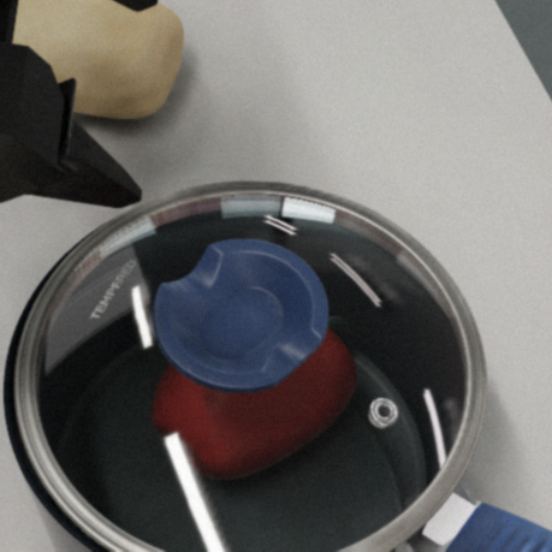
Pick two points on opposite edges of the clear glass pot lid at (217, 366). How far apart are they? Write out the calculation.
Physical span ≈ 17.0 cm
Opposite edges: (14, 366), (485, 366)
Span in the image = 485 − 14 = 471 px
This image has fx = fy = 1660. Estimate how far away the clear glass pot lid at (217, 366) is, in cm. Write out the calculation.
Distance = focal length × physical span ÷ span in the image = 1660 × 17.0 ÷ 471 = 59.9 cm
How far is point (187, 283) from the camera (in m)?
0.584
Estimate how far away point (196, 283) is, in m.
0.585
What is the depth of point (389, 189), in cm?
76.6
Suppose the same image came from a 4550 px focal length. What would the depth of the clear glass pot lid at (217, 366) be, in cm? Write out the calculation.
Distance = focal length × physical span ÷ span in the image = 4550 × 17.0 ÷ 471 = 164.2 cm
